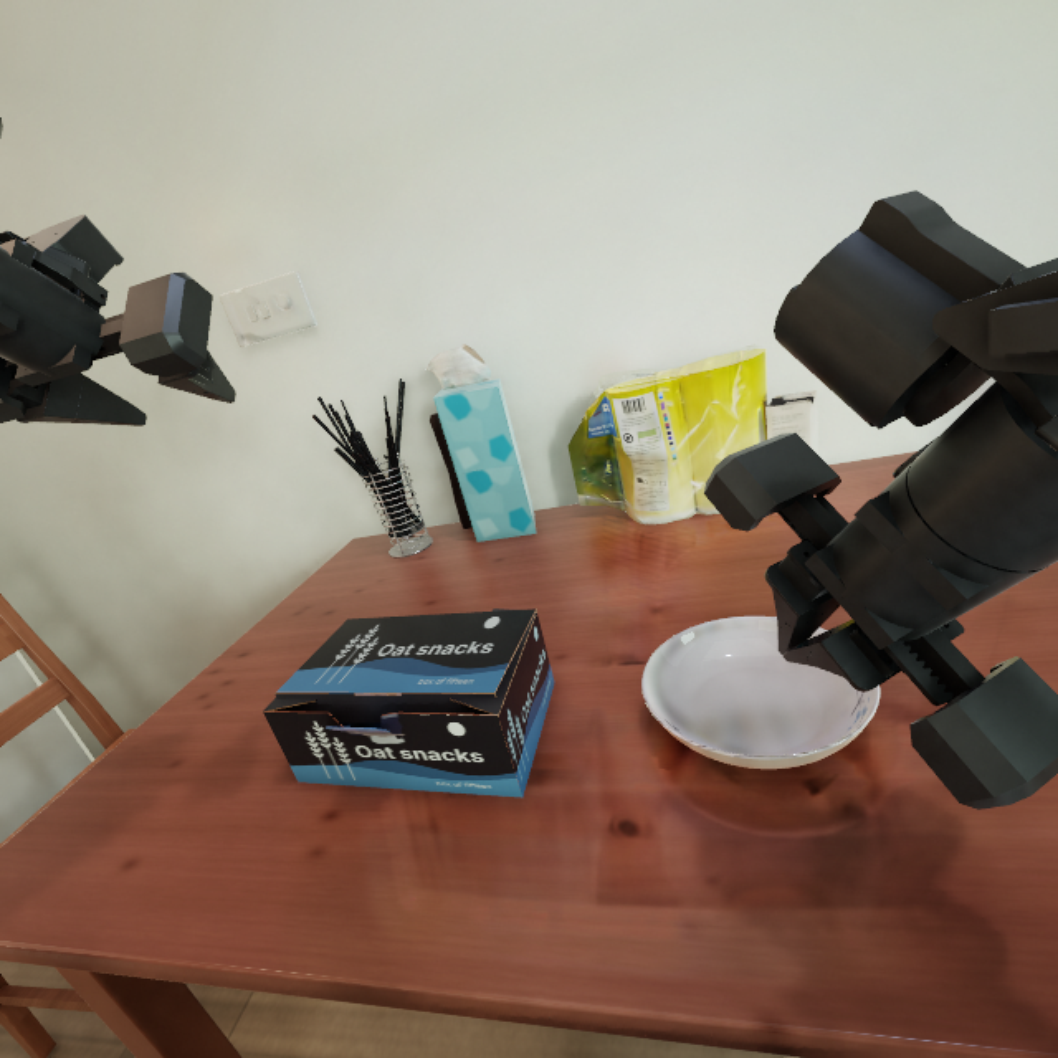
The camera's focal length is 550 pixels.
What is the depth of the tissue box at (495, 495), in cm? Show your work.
True span ≈ 12.6 cm
Edge pixels: (488, 467), (506, 537)
Span in pixels = sqrt((506 - 488)^2 + (537 - 467)^2) = 72 px
Distance = focal length * true span / span in pixels = 550 * 12.6 / 72 = 96.2 cm
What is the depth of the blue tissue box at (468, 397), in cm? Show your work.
True span ≈ 19.8 cm
Edge pixels: (455, 349), (488, 467)
Span in pixels = sqrt((488 - 455)^2 + (467 - 349)^2) = 123 px
Distance = focal length * true span / span in pixels = 550 * 19.8 / 123 = 88.5 cm
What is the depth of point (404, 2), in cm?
77.9
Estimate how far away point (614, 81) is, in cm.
76.8
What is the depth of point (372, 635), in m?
0.555
